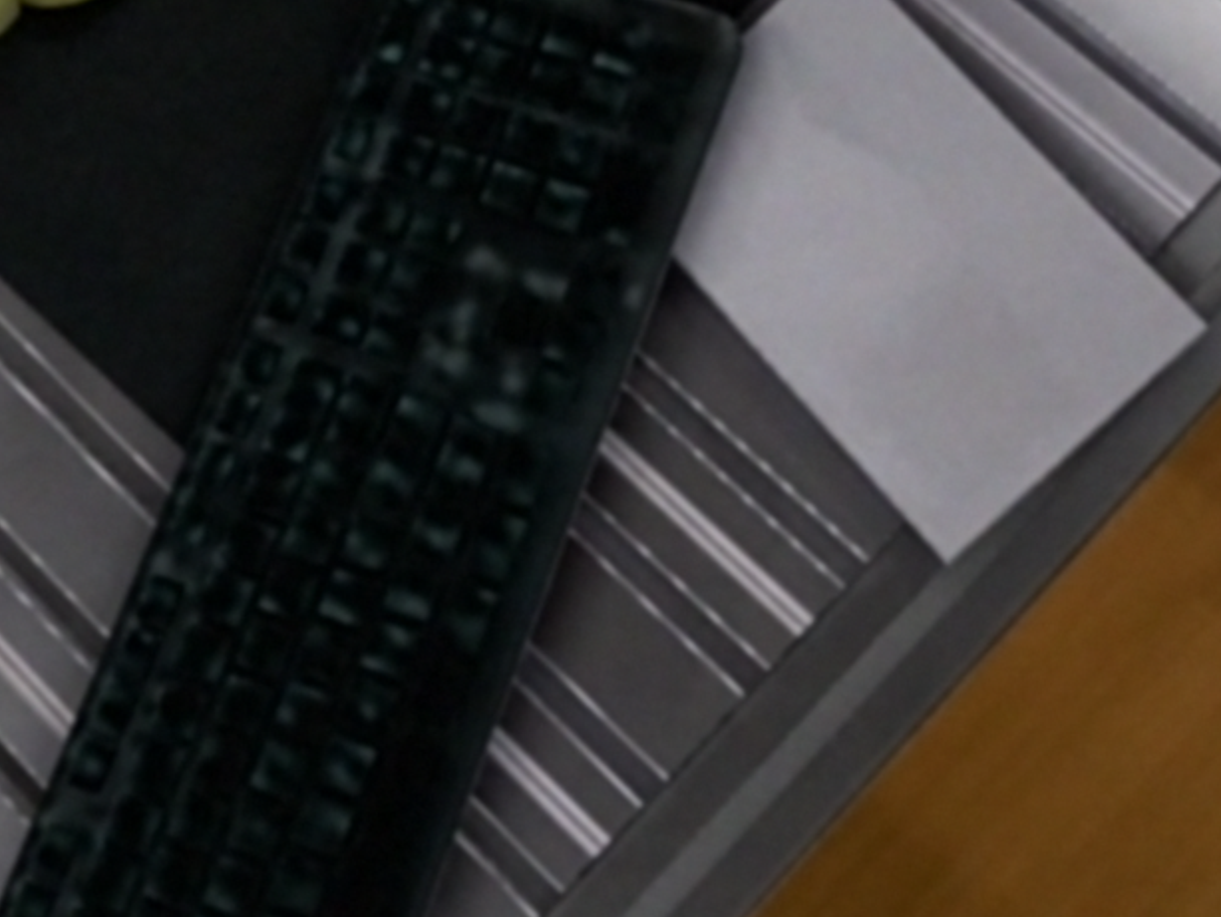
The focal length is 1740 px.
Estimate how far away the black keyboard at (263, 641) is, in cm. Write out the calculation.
Real size ≈ 10.8 cm
Edge pixels: (127, 591), (495, 727)
Size in pixels = √((495 - 127)² + (727 - 591)²) = 392 px
Distance from the camera = focal length · real size / size in pixels = 1740 · 10.8 / 392 = 47.9 cm
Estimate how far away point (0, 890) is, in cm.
47.6
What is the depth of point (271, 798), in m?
0.45
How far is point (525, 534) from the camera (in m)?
0.46
